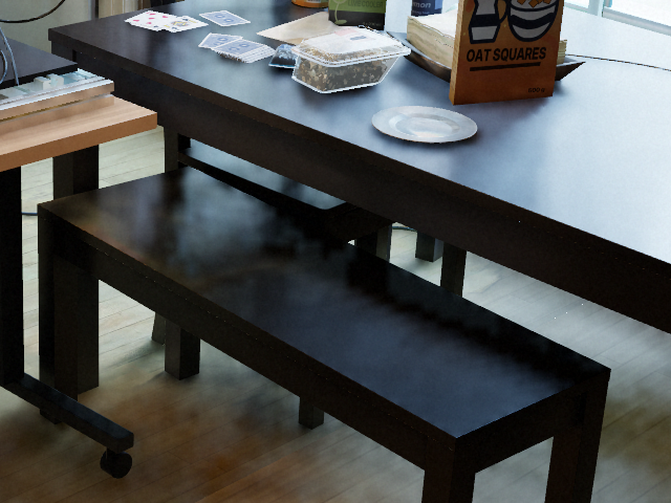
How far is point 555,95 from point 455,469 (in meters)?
0.768

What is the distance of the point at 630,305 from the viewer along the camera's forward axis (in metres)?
2.203

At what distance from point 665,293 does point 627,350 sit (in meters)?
1.403

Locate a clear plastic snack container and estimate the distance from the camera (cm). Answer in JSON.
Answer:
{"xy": [355, 64], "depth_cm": 267.3}

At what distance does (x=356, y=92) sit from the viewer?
2701mm

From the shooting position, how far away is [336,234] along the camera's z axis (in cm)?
301.2

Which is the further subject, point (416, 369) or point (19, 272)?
point (19, 272)

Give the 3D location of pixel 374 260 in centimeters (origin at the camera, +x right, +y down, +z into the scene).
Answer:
(6.9, 1.6, 280.8)

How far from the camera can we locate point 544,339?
2567 millimetres

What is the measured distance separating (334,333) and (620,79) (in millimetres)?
743

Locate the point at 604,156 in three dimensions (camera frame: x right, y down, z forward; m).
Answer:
(0.416, -0.147, 2.488)

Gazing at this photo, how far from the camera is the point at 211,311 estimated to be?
2.621 m

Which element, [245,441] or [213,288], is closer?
[213,288]

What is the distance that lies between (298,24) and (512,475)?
936 millimetres

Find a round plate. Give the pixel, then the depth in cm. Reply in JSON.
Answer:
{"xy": [433, 119], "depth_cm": 259.0}

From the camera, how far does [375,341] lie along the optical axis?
2.522 meters

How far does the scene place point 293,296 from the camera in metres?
2.653

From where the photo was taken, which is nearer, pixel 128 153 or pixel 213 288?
pixel 213 288

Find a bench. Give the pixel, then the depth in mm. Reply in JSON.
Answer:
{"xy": [474, 406], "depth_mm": 2349}

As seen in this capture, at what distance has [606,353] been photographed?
3518 millimetres
